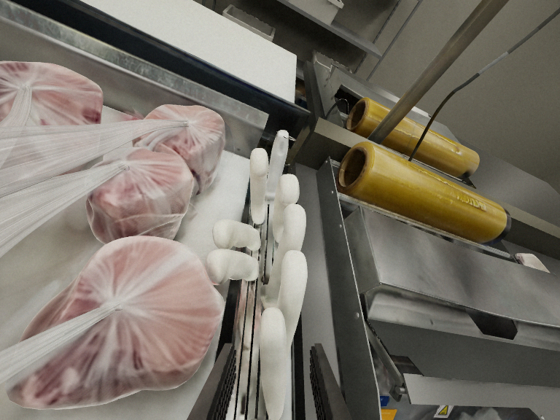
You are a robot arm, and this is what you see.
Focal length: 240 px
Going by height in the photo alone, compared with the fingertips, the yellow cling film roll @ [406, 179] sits higher.
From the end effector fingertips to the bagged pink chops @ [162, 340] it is 0.080 meters.
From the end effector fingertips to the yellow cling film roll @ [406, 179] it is 0.364 meters.
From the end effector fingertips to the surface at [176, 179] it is 0.211 meters.
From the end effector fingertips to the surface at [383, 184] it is 0.330 meters.
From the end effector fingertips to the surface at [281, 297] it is 0.055 meters.
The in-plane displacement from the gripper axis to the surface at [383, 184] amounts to 0.176 meters right and 0.131 meters up.
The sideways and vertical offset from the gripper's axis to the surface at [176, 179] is 0.113 meters left and 0.125 meters up.
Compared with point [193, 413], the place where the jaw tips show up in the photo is higher.
